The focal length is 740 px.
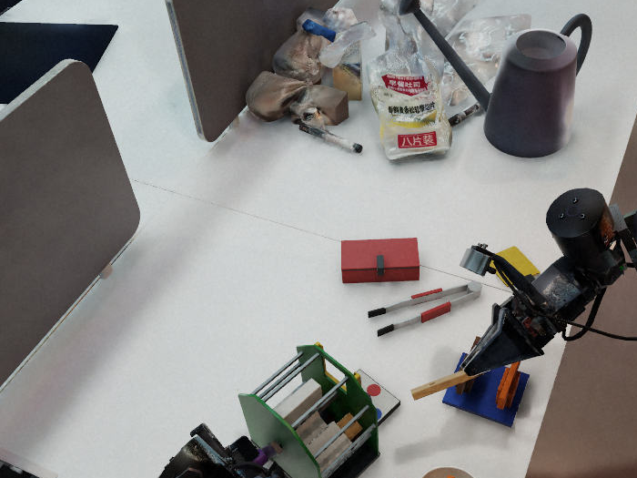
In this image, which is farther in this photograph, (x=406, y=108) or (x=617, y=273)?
(x=406, y=108)

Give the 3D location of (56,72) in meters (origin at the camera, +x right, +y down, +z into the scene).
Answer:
(-0.330, -0.211, 0.975)

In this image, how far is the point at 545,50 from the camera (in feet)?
4.300

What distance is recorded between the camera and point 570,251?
0.735 m

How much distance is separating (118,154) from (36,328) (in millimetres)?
276

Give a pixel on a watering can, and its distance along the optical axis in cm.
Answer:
[538,77], 120.2 cm

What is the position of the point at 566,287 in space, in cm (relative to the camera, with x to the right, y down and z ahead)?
(26.0, 5.0, 76.1)

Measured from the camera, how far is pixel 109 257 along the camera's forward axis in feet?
3.864

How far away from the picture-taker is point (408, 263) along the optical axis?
1.111m

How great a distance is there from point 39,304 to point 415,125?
2.145 ft

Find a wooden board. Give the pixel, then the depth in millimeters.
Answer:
[429, 389], 781 millimeters

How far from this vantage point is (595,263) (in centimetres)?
74.1

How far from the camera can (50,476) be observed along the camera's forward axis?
0.959 metres

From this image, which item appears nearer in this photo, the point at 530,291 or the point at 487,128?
the point at 530,291

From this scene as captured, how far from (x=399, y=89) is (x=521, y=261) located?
1.205 ft

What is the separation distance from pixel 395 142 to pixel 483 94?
0.199 m

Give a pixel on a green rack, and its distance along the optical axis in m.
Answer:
(281, 433), 0.838 m

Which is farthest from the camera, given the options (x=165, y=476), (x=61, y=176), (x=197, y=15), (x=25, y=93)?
(x=197, y=15)

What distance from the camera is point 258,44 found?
1418 millimetres

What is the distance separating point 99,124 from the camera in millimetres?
1072
